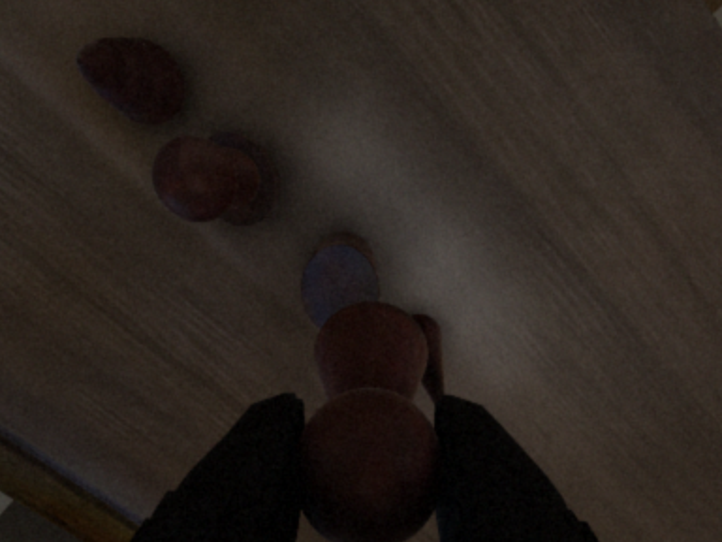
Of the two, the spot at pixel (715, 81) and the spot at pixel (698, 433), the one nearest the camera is the spot at pixel (715, 81).
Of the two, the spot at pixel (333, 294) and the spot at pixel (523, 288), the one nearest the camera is the spot at pixel (333, 294).
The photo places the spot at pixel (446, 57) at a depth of 0.206 m.
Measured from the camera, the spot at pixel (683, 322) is 0.232 m away.
